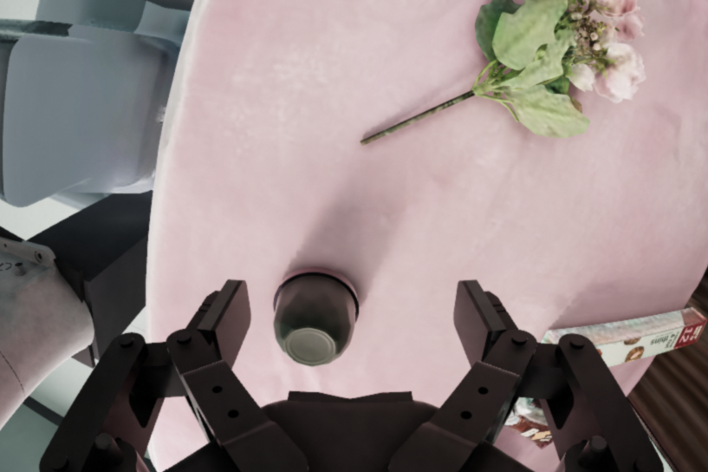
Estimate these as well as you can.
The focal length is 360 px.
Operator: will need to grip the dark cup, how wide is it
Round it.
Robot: 3 inches.
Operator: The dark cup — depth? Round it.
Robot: 11 inches.
